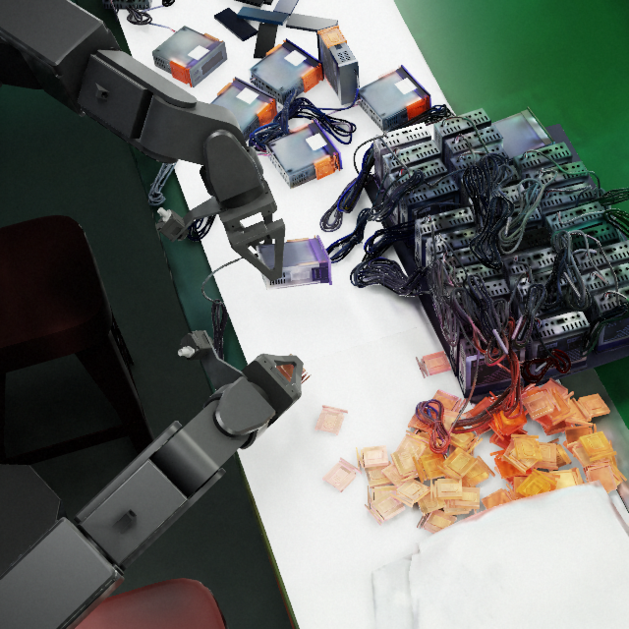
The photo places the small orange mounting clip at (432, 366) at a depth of 6 feet.
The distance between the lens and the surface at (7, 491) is 8 feet.
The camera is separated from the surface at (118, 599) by 7 feet.
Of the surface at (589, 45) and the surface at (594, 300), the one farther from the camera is the surface at (589, 45).
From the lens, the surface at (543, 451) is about 6 feet away.
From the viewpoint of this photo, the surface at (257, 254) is 6 feet away.
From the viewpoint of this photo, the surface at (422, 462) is 6 feet away.
